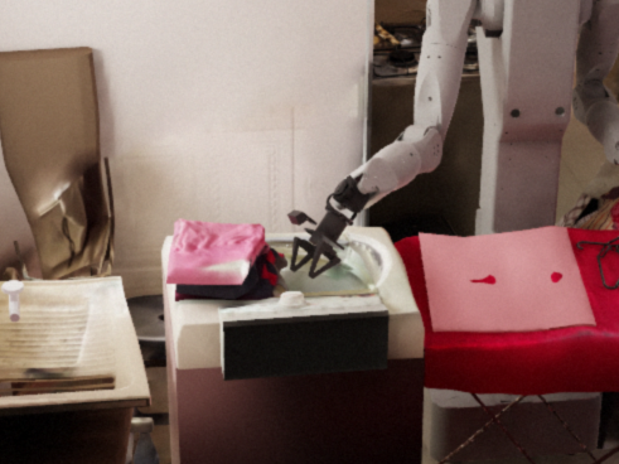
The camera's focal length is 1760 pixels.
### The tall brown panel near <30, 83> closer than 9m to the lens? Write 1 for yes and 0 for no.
1

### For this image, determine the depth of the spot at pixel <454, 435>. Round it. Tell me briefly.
I'd estimate 5.0m.

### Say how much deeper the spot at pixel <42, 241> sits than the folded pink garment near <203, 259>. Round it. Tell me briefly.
Estimated 1.1m.

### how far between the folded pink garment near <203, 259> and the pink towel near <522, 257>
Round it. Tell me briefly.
My estimate is 0.9m.

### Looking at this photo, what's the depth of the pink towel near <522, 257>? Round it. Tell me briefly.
I'd say 4.5m.

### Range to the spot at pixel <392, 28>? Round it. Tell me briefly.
Depth: 5.9m.

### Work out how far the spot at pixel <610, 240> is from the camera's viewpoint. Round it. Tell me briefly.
Approximately 4.6m.

